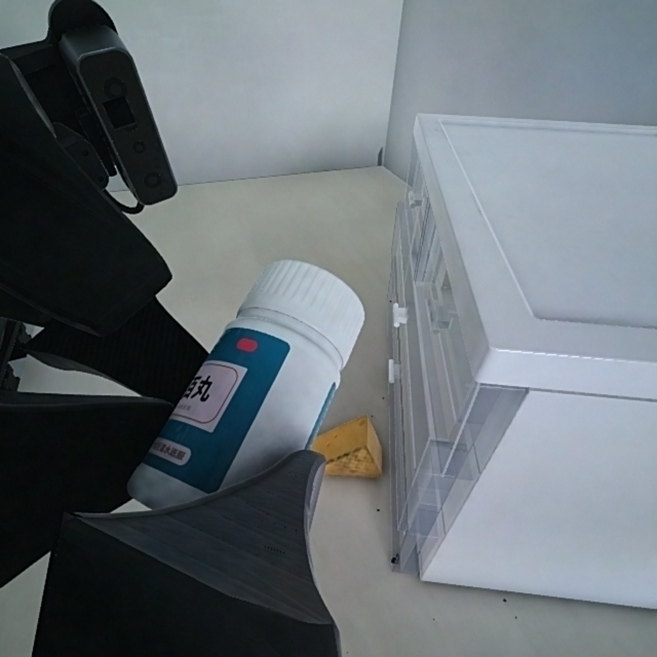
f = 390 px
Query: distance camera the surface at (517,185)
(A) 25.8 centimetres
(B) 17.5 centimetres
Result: A
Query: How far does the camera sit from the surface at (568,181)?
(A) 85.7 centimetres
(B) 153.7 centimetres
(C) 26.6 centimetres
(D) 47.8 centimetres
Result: C
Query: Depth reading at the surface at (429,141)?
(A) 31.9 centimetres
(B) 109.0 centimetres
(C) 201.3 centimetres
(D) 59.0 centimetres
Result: A
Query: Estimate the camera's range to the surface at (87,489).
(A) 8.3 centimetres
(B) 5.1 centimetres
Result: A
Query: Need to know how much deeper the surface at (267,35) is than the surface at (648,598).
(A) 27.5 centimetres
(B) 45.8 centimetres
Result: B
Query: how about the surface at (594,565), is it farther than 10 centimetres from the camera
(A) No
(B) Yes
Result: B
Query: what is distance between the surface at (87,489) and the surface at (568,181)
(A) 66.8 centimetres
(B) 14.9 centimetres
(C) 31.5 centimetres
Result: C
